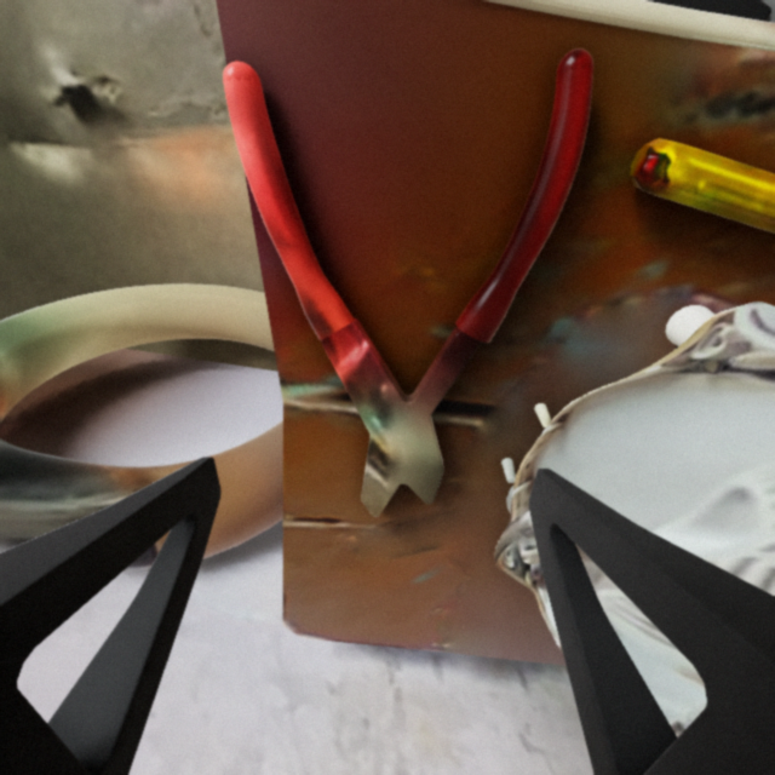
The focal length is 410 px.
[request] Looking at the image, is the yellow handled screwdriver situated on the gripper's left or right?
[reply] right
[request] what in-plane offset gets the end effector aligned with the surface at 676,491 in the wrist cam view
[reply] 0.146 m right; 0.066 m down
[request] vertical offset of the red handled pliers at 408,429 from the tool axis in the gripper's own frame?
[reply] 0.045 m down
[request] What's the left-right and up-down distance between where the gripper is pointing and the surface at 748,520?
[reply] 0.175 m right; 0.072 m down
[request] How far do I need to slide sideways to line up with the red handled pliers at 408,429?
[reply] 0.014 m right
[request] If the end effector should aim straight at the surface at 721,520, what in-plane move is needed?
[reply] 0.166 m right; 0.076 m down
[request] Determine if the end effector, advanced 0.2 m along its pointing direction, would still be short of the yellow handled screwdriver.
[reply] no
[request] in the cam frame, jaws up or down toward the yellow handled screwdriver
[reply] up
